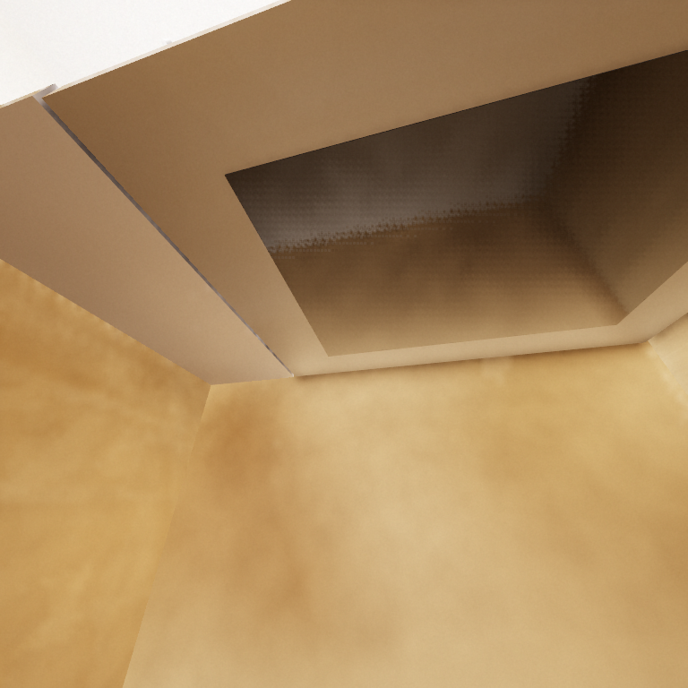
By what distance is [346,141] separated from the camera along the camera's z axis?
82 mm

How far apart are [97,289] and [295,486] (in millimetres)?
169

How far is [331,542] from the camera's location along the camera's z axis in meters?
0.164

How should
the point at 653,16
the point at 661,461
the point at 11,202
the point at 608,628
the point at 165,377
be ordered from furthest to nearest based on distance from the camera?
1. the point at 165,377
2. the point at 661,461
3. the point at 608,628
4. the point at 11,202
5. the point at 653,16

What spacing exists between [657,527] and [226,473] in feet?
0.862

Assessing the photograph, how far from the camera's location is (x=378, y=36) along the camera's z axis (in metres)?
0.064

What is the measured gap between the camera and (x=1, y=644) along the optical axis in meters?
0.110

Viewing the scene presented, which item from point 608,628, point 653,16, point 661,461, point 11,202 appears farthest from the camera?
point 661,461

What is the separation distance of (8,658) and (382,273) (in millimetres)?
234

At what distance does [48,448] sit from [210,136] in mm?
166

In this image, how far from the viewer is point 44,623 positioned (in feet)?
0.402

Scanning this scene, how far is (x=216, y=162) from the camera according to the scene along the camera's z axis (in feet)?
0.286

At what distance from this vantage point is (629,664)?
0.381 ft

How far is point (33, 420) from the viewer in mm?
127

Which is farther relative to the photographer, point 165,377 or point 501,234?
point 165,377

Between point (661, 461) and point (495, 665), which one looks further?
point (661, 461)

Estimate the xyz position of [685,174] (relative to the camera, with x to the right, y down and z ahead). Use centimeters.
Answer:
(11.7, -5.8, 8.9)

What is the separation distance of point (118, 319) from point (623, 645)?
1.018 feet

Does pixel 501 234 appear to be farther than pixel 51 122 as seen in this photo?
Yes

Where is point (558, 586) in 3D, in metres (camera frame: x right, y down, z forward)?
(0.109, 0.124, 0.133)

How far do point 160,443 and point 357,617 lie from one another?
16.9 cm

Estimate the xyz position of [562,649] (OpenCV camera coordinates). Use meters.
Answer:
(0.103, 0.143, 0.123)

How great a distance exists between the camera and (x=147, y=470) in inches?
7.05
